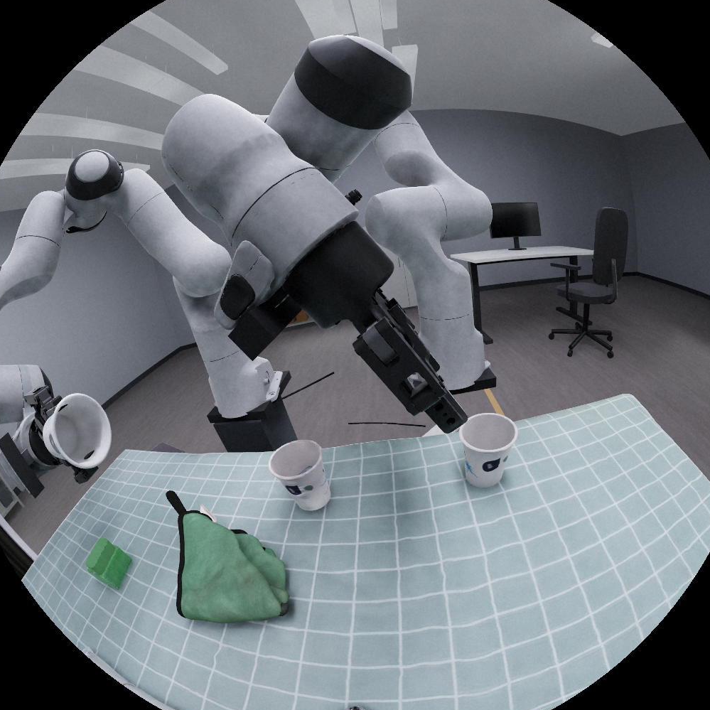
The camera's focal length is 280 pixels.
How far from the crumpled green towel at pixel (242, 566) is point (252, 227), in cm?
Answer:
around 31.3 centimeters
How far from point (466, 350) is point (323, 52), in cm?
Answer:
around 50.2 centimeters
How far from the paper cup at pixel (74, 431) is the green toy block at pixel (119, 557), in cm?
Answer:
around 21.2 centimeters
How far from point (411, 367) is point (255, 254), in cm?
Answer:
around 11.9 centimeters
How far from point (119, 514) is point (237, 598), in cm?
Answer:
around 37.5 centimeters
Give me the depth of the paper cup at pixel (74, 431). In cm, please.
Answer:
around 20.3 centimeters
